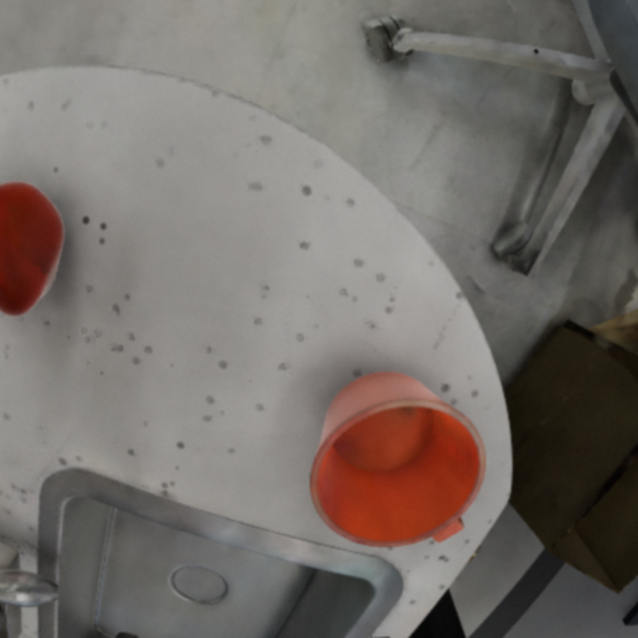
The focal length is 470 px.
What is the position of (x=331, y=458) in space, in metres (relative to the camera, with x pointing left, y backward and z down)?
(-0.005, -0.171, 0.052)

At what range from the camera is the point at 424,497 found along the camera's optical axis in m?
0.16

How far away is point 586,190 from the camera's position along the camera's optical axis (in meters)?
0.71

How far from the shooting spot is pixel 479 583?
93.2 centimetres

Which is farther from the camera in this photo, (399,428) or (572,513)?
(572,513)

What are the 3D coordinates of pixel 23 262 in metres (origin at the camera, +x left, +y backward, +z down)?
(0.093, -0.126, -0.018)

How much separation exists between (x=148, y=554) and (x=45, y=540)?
0.10 meters

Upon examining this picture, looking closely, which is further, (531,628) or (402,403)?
(531,628)

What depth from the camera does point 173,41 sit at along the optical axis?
0.62m

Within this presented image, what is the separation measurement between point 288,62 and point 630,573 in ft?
3.13

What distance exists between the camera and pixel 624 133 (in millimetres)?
687

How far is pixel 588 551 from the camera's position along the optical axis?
634 millimetres

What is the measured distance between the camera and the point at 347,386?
17.4 cm

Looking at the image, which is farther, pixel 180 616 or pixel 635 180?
pixel 635 180

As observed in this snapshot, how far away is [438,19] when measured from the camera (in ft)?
2.07

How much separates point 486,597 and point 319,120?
3.573 feet

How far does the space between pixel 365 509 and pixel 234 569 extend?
0.561ft

